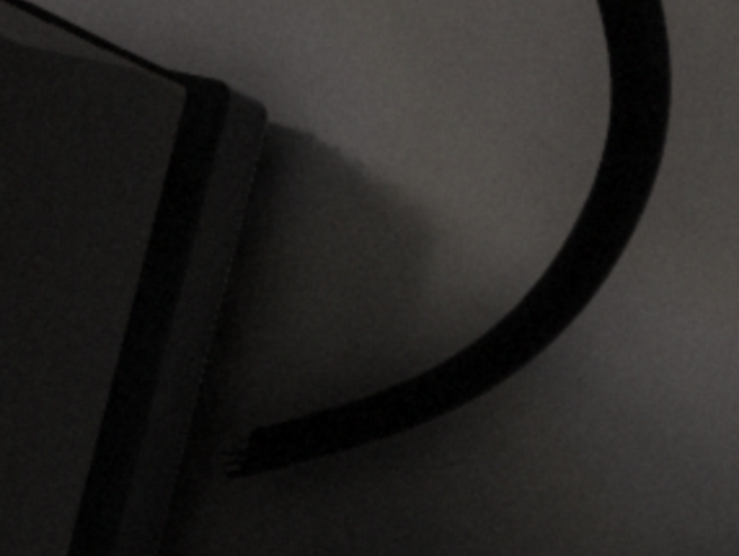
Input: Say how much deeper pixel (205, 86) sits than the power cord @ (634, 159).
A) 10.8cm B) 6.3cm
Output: B
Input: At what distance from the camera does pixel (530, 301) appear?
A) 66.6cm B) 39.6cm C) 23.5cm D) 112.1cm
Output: C
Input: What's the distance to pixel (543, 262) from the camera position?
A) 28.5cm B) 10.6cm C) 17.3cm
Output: A
